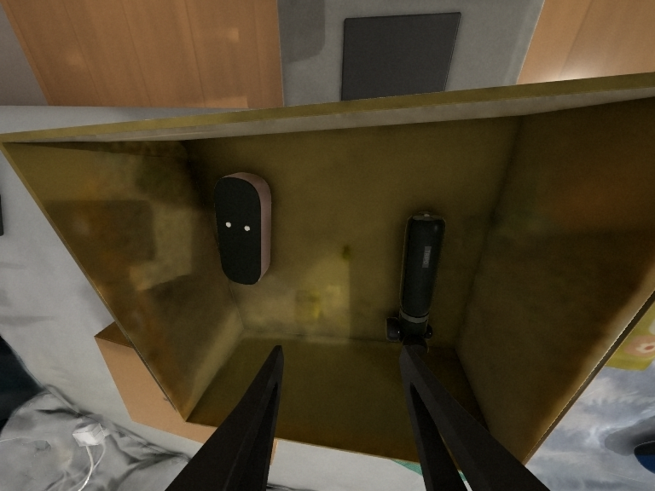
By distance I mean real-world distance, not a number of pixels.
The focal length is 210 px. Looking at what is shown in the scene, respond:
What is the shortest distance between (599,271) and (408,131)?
0.446 ft

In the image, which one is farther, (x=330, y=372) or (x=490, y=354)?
(x=330, y=372)

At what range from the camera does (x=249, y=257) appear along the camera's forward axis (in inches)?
8.27

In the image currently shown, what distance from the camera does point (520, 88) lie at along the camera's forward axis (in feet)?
0.203

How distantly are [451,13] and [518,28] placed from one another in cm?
11.5

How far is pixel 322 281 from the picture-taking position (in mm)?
242

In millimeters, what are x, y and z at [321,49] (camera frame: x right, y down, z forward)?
(-12, -380, 415)

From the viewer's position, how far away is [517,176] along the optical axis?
15.5 centimetres

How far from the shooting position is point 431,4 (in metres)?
0.365

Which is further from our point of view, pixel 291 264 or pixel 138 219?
pixel 291 264

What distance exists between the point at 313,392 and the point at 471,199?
9.29 inches

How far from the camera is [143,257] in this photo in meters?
0.162

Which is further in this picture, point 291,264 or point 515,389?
point 291,264

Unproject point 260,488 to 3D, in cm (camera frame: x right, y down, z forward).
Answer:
(-2.5, 9.2, 8.1)

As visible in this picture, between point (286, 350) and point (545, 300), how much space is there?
9.74 inches

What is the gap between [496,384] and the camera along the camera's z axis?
174 mm

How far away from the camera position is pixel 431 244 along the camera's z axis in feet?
0.559

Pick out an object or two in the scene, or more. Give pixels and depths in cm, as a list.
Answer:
- white corded square (92, 433): 50.7 cm
- black cylinder (420, 295): 19.3 cm
- black pink rounded block (237, 230): 19.8 cm
